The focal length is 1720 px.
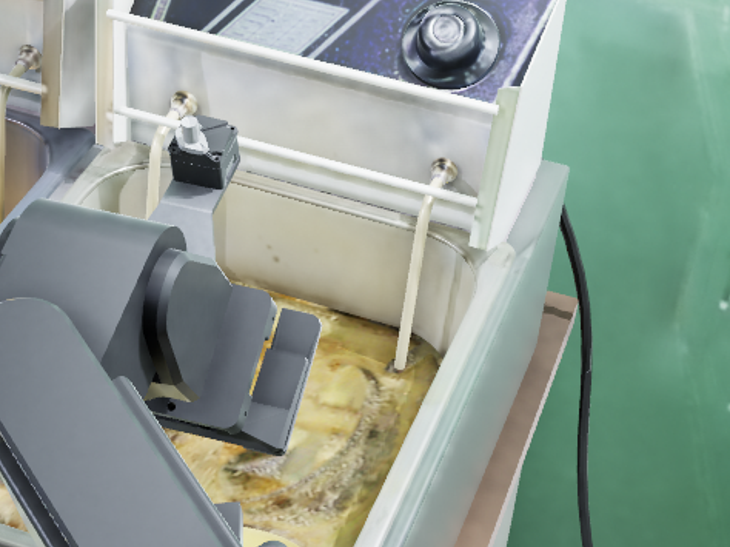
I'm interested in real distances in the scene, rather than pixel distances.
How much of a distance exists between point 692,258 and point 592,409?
0.641 feet

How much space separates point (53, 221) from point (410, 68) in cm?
36.8

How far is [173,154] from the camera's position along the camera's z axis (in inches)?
30.99

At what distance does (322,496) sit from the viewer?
966mm

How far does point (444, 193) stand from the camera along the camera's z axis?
0.989 meters

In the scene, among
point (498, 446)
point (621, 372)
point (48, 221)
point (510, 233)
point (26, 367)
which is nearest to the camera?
point (26, 367)

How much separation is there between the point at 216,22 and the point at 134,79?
71 millimetres

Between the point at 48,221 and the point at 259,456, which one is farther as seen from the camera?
the point at 259,456

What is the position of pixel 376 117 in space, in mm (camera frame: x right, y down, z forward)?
(7, -92, 1022)

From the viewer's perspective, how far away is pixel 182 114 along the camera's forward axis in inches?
41.45

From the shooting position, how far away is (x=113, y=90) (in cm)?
102.3

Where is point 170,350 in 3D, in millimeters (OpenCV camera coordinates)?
(-78, 31, 691)

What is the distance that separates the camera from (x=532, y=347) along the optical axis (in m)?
1.182

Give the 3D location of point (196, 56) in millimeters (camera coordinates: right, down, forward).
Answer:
(-101, -131, 1040)

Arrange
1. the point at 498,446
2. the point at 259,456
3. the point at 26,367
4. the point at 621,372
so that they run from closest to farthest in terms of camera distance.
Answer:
the point at 26,367 → the point at 259,456 → the point at 498,446 → the point at 621,372

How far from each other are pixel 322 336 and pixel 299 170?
0.342 feet

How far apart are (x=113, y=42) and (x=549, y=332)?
15.78 inches

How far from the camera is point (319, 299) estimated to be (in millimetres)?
1092

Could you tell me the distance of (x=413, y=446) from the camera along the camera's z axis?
2.942 ft

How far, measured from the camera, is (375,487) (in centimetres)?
97.4

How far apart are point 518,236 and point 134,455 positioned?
484mm

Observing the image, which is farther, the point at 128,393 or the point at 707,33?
the point at 707,33
